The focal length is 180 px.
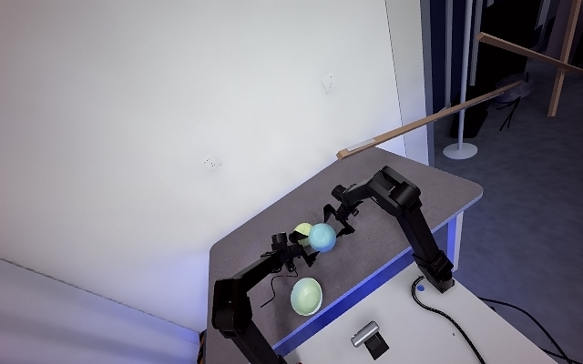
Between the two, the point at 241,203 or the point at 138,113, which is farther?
the point at 241,203

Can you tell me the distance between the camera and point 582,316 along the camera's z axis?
887 mm

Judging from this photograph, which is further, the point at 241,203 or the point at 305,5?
the point at 241,203

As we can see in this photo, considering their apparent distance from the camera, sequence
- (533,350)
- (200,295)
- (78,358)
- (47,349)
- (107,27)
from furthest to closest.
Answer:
(200,295) > (78,358) > (47,349) > (107,27) > (533,350)

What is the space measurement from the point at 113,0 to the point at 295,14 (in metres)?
0.760

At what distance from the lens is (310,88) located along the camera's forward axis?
3.677ft

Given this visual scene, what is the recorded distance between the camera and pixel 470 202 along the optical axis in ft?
2.507

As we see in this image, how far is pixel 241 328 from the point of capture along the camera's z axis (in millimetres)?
443

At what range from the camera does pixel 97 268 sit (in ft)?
3.736

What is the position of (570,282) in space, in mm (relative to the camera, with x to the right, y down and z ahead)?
(1476, 532, 975)

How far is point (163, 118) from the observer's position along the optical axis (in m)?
0.931

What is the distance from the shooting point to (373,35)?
43.98 inches

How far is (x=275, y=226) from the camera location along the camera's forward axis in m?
1.192

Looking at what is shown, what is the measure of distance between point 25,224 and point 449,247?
7.442ft

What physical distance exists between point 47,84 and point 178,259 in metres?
1.118

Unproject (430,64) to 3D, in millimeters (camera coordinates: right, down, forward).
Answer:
(1008, -856, 1338)

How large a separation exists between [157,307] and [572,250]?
2726 mm

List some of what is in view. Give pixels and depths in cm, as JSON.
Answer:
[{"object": "green bowl", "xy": [311, 303], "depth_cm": 75.6}, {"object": "blue bowl", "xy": [318, 238], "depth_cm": 83.9}]
